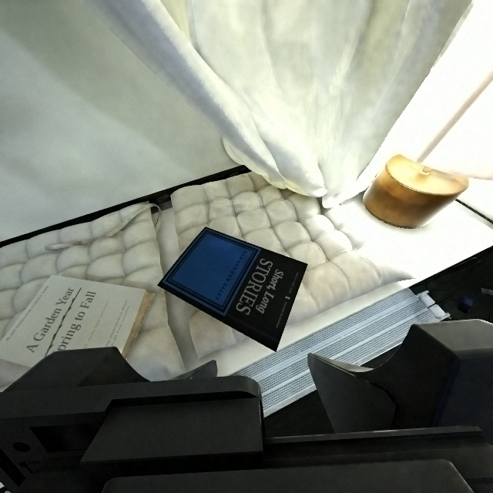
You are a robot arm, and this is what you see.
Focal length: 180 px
Input: How far to the left or right of where the gripper is pointing is point (313, 175)?
Output: 11.0 cm to the right
Input: tool tip to point (123, 26), distance please
Output: Roughly 26.8 cm
Input: What is the lateral distance, with direction, from the gripper tips to point (236, 41)?
Output: 2.2 cm to the left
Input: Work out how far point (236, 41) is from the camera's viewpoint.
Output: Roughly 17.9 cm
Input: Going 14 cm along the direction the fingers point: short of point (313, 175) still?
Output: Yep
